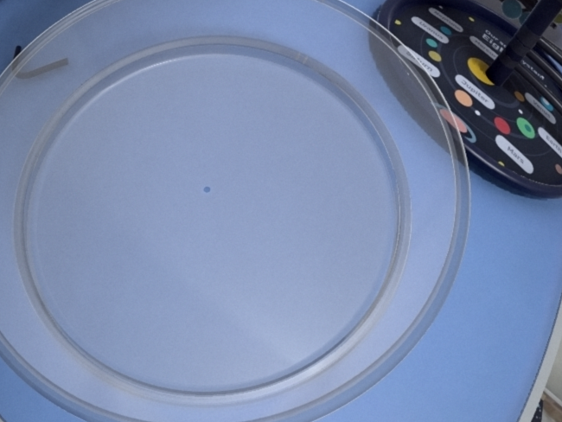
Measured from the camera, the solar system model at x=512, y=94 is 0.140 m away.
Of the spot at pixel x=45, y=414 and the spot at pixel x=514, y=358, the camera is closer to the spot at pixel x=45, y=414.
From the camera's viewpoint, the closer of the spot at pixel x=558, y=195 and the spot at pixel x=488, y=417 is the spot at pixel x=488, y=417.
